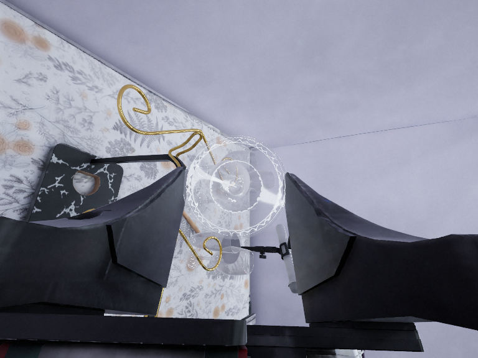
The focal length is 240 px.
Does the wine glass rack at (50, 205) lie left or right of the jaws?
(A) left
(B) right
(A) left
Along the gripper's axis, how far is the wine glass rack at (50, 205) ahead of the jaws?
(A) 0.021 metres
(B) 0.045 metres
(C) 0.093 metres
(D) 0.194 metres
(C) 0.093 metres
